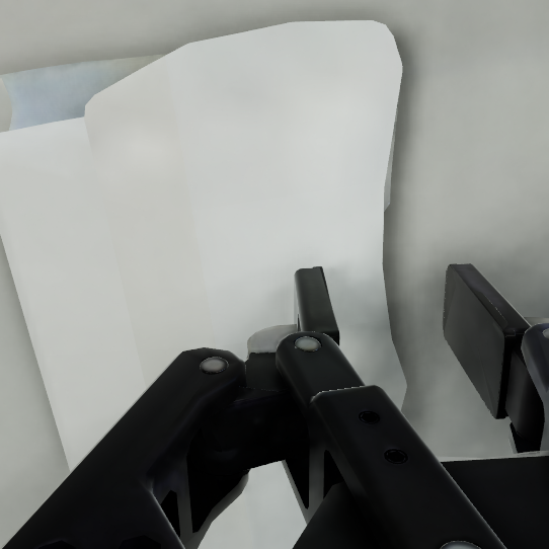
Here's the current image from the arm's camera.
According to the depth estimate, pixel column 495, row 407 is 143 mm from the camera.
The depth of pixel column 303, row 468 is 126 mm.
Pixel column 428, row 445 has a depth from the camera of 217 mm.
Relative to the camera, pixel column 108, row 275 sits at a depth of 177 mm.
